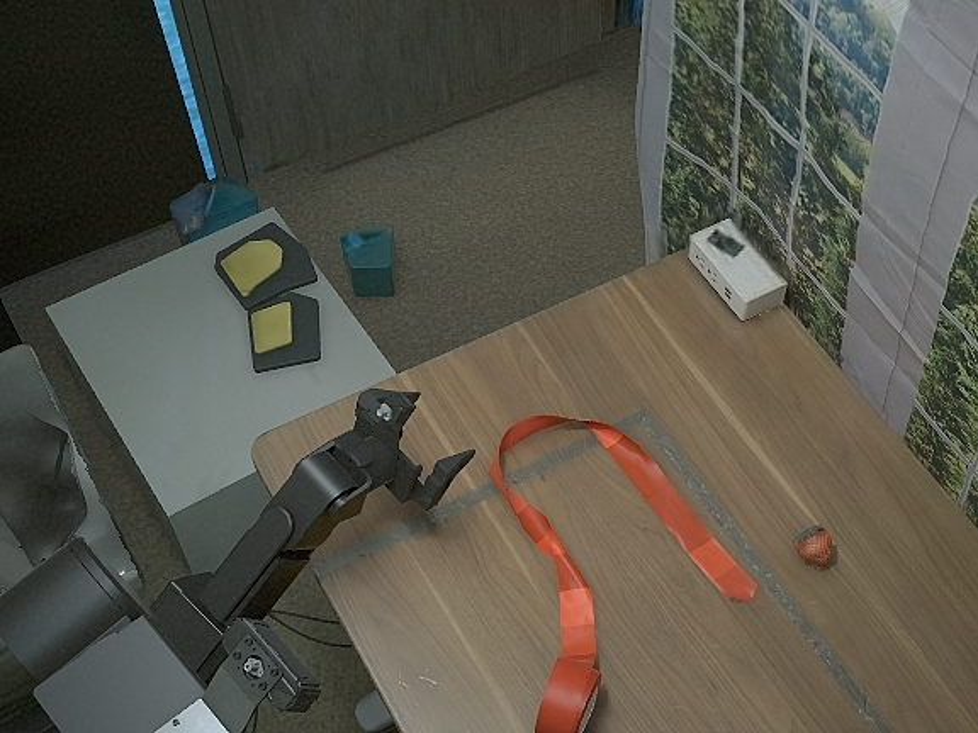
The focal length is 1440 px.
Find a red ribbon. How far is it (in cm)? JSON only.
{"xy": [574, 698], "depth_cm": 155.8}
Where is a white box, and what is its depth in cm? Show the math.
Pixel: (720, 260)
Edge pixels: (702, 230), (770, 308)
Apparent span = sqrt((770 - 702)^2 + (308 - 230)^2) = 103 px
Physical span: about 14.7 cm
Depth = focal length * physical span / apparent span = 1440 * 14.7 / 103 = 205.5 cm
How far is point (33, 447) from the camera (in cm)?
244.8
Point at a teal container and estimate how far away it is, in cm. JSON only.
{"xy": [201, 195], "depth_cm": 291.2}
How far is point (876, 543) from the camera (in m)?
1.79
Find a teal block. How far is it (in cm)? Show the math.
Pixel: (359, 253)
Edge pixels: (365, 223), (375, 296)
Apparent span = sqrt((375 - 365)^2 + (296 - 223)^2) = 74 px
Physical span: about 15.8 cm
Depth = focal length * physical span / apparent span = 1440 * 15.8 / 74 = 307.5 cm
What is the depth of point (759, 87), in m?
1.80
